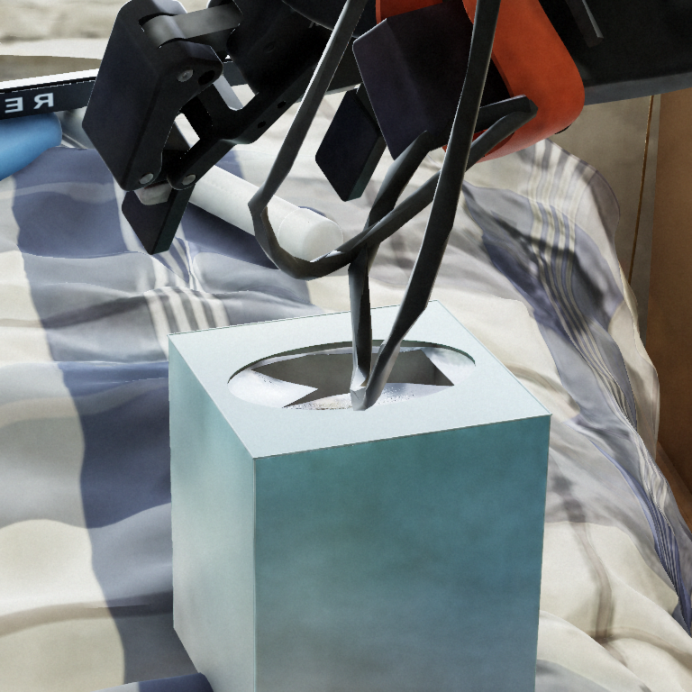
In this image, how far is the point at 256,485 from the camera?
760 mm

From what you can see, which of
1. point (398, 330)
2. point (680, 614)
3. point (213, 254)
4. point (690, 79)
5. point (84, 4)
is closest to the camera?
point (398, 330)

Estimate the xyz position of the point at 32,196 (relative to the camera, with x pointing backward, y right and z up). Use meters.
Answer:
(-1.299, -0.182, 0.087)

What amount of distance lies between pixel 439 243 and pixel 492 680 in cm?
41.1

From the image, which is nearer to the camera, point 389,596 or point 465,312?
point 389,596

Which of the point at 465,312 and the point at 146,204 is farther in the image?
the point at 465,312

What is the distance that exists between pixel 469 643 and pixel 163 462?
0.817 ft

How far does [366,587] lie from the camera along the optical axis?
79.2 cm

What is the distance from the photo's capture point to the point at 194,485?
0.84 meters

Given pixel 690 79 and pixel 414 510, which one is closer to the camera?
pixel 690 79

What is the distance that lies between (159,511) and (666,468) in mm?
1221

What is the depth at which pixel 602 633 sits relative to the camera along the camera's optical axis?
3.239 feet

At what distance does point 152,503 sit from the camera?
1.00 m

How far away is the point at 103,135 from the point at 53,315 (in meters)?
0.51

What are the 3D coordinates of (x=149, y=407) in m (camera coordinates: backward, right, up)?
(-1.035, -0.091, -0.029)

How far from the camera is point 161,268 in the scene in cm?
122.0

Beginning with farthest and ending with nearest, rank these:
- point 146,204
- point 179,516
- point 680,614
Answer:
point 680,614 > point 179,516 > point 146,204

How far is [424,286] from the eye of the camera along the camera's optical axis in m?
0.45

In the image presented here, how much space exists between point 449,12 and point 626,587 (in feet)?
1.61

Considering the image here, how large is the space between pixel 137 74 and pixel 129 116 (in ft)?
0.05

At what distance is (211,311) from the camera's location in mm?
1178

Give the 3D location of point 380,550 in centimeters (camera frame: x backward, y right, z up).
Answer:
(-78.8, 1.2, -7.2)

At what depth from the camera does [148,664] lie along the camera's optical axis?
0.93 m
